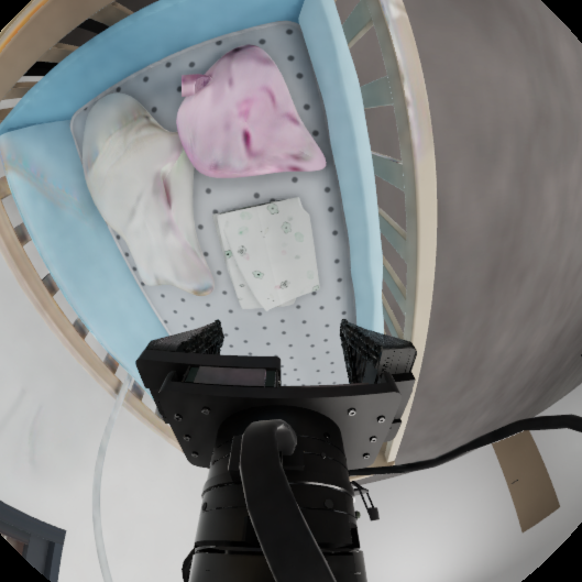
Tell me how far the end effector's fingertips are from the cream cloth @ (x=161, y=222). Measure in inches. 10.6 in
How far must the end effector move forward until its tips are level with the blue crib bumper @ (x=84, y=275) in inches? 5.1 in
On which side, left or right, of the fingers is the pink baby garment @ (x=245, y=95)? left
Break down the path from the hand to the spot at (x=329, y=52) into its three gripper-frame parts. Measure in inches. 1.9 in to the right, 10.0 in up, 3.9 in forward
The spot at (x=374, y=243), relative to the gripper: left side or right side? right
Is the folded white patterned cloth @ (x=250, y=251) beyond where the jaws end up after a 18 in advance along their pointing direction? no
